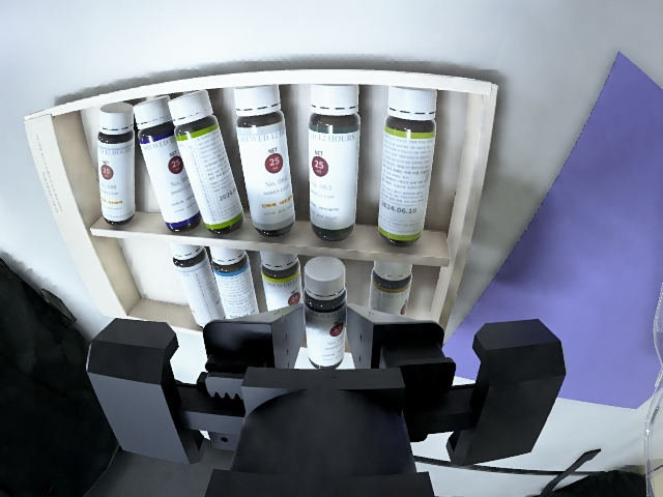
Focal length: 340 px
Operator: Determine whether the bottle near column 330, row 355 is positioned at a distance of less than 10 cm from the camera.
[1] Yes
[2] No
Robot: [2] No
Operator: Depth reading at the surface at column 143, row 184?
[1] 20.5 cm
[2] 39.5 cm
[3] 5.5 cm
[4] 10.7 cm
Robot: [1] 20.5 cm
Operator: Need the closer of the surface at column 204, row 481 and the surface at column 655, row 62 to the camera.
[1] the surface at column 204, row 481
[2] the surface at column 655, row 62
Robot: [2] the surface at column 655, row 62
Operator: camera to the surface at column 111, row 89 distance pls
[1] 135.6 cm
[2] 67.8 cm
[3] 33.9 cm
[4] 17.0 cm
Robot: [4] 17.0 cm
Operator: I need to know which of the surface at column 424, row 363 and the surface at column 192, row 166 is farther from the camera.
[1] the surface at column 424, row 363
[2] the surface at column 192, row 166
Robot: [2] the surface at column 192, row 166
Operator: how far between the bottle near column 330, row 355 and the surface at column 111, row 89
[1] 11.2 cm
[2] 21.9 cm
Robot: [2] 21.9 cm
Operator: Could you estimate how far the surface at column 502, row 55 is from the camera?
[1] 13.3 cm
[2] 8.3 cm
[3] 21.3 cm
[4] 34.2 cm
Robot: [1] 13.3 cm
